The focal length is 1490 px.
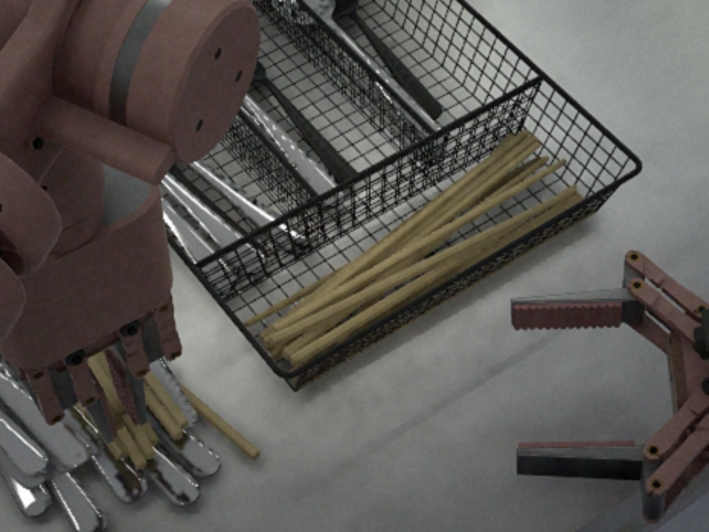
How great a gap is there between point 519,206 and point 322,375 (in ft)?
0.584

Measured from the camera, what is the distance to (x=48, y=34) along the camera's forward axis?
45.4 centimetres

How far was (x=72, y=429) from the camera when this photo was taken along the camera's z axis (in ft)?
2.693

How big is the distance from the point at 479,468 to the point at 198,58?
1.396 ft

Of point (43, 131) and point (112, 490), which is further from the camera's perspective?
point (112, 490)

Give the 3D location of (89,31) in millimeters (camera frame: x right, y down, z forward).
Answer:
(-81, -72, 458)

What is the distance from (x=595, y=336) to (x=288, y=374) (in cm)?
19.4

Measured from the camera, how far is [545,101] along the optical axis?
0.990 m

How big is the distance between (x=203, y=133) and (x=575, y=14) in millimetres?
609

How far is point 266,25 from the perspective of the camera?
1.031 meters

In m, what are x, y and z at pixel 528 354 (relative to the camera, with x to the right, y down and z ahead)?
(0.101, 0.051, 0.867)

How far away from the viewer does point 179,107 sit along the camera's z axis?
0.452 m

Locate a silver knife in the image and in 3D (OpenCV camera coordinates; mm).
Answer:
(215, 226), at (-84, -24, 904)

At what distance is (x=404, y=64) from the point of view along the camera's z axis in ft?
3.311

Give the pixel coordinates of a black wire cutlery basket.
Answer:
(266, 357)

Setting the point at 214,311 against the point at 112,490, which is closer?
the point at 112,490

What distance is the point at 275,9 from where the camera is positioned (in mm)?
1040

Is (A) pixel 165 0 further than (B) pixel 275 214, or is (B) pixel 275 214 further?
(B) pixel 275 214

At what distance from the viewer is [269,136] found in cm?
94.7

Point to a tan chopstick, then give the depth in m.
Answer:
[288,302], 0.878 m
